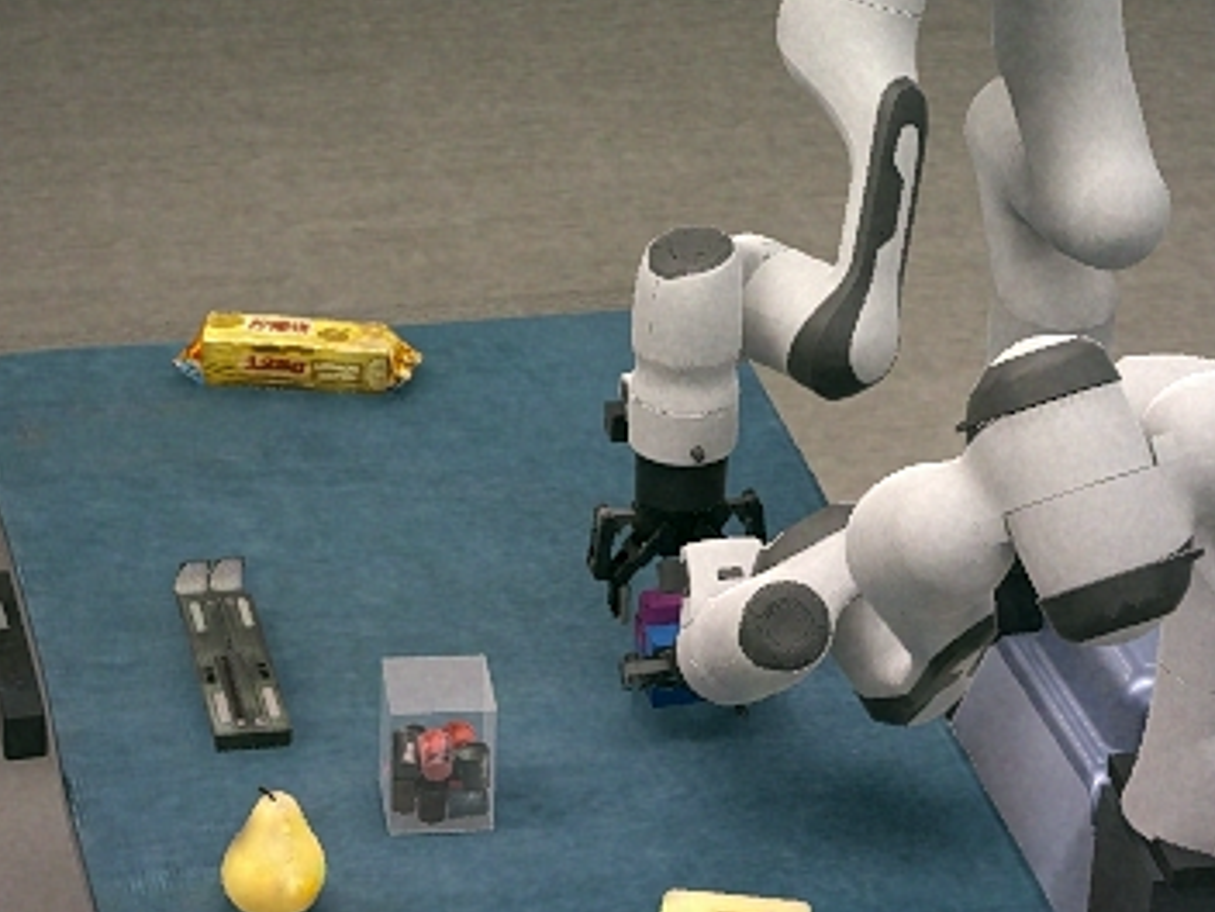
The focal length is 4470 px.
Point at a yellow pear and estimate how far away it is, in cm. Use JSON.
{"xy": [267, 875], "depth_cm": 334.7}
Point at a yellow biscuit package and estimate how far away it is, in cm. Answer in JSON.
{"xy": [264, 364], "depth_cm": 412.6}
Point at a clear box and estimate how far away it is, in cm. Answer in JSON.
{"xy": [436, 765], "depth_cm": 346.9}
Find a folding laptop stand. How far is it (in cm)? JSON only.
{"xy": [250, 689], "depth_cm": 364.2}
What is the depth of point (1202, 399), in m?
3.123
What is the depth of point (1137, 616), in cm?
307.4
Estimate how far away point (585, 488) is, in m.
4.006
